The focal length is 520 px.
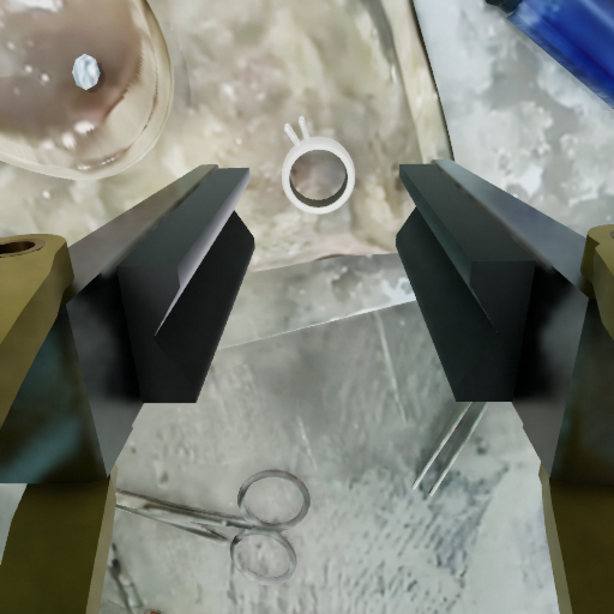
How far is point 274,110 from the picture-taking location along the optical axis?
0.529 ft

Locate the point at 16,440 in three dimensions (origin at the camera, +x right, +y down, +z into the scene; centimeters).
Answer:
(-3.2, 1.5, 5.8)

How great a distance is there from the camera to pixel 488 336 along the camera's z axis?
6.8 centimetres

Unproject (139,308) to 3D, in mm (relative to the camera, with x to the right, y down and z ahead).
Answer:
(-21, 0, 66)

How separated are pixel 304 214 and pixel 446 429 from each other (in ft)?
0.367

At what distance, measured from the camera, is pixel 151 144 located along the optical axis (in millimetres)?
154

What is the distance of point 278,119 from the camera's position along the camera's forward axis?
16.2 centimetres

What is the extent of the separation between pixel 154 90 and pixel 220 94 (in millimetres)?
20

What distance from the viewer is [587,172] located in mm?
192

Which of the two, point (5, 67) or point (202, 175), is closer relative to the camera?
point (202, 175)

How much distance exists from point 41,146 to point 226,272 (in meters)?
0.098

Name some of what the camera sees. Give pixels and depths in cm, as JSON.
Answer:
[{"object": "metal tweezers", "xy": [477, 408], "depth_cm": 21.7}, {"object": "scissors", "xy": [184, 518], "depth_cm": 23.8}, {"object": "small ring", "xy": [315, 205], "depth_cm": 16.6}]

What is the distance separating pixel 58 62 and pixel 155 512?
0.185 metres

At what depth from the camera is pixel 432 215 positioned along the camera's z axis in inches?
3.35

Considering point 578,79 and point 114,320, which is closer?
point 114,320

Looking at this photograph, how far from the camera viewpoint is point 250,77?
0.159 m

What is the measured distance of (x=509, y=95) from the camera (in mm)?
187

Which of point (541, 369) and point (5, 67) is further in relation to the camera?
point (5, 67)
